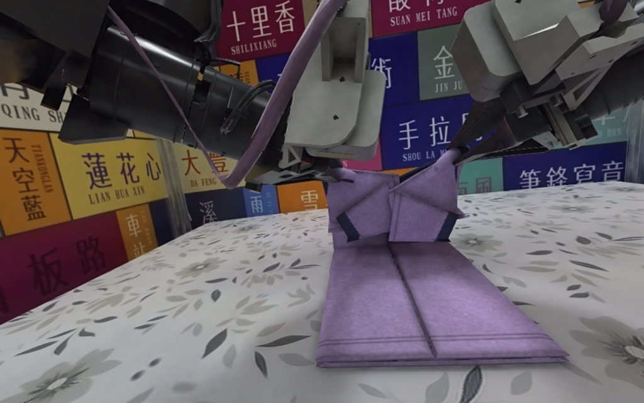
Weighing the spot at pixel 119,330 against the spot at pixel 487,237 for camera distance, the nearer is the spot at pixel 119,330.
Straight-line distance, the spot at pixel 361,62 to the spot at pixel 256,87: 6 centimetres.
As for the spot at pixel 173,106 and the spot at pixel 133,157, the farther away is the spot at pixel 133,157.
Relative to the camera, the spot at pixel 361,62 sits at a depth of 12 centimetres.
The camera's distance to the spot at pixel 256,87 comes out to 15 centimetres.
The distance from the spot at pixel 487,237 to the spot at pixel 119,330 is 49 centimetres.
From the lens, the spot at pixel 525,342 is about 19 centimetres away.
